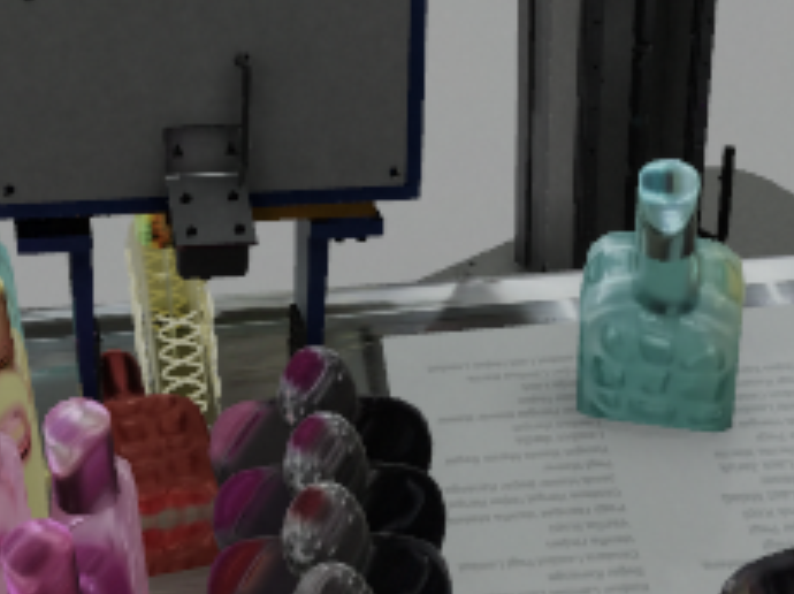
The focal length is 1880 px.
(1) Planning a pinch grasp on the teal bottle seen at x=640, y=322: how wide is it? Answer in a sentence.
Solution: It measures about 5.8 centimetres.
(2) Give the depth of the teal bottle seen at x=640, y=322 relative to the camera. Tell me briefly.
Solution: About 71.1 centimetres from the camera.
